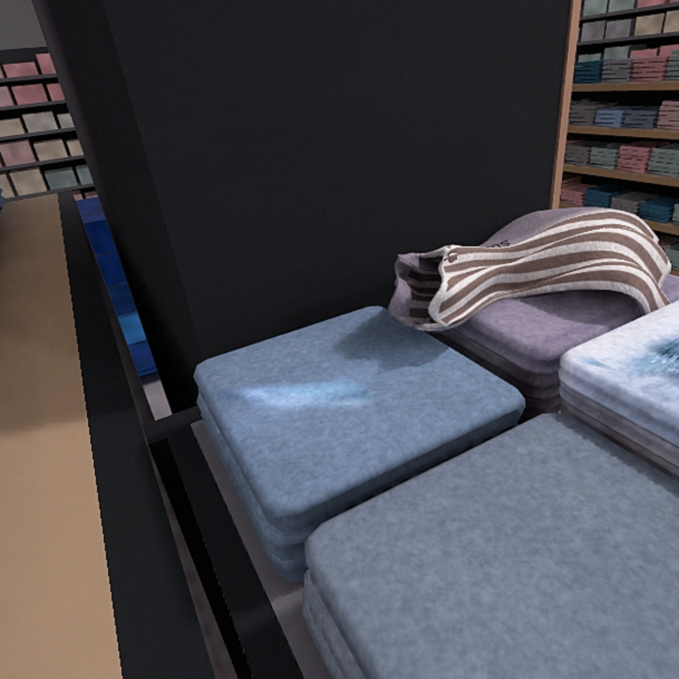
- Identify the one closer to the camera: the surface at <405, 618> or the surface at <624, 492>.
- The surface at <405, 618>
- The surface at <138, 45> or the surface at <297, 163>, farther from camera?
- The surface at <297, 163>
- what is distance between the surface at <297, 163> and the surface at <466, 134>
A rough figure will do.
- 0.18 meters
